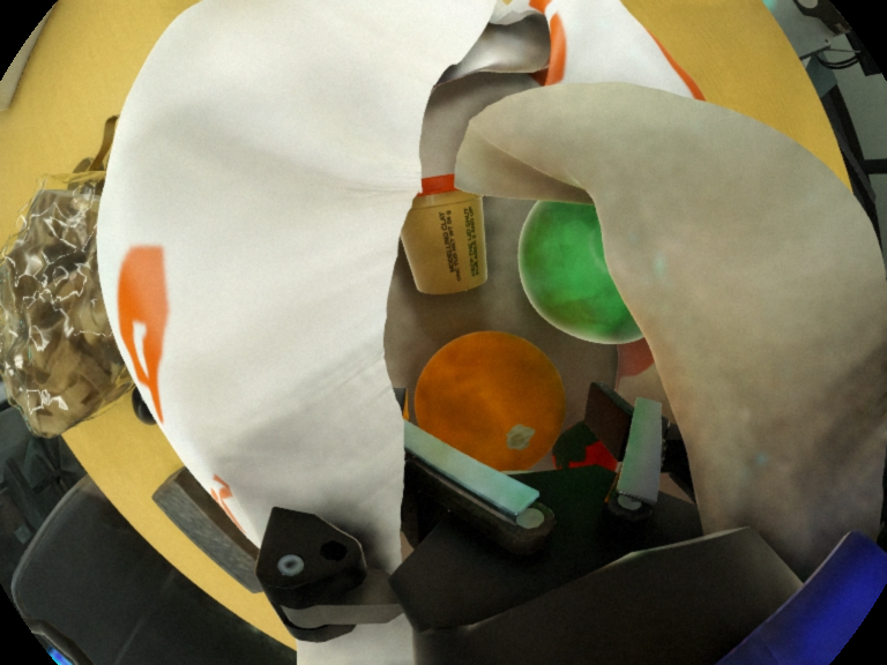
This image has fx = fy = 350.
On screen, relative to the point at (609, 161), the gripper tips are lower.
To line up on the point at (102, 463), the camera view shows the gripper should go down.
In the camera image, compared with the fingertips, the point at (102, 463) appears lower.
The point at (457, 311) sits 19.7 cm from the camera.
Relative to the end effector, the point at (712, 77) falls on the right.
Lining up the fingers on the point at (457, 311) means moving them 1.6 cm to the left and 3.3 cm up.
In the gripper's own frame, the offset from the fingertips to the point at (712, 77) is 19.0 cm to the right, 22.5 cm up and 5.1 cm forward.
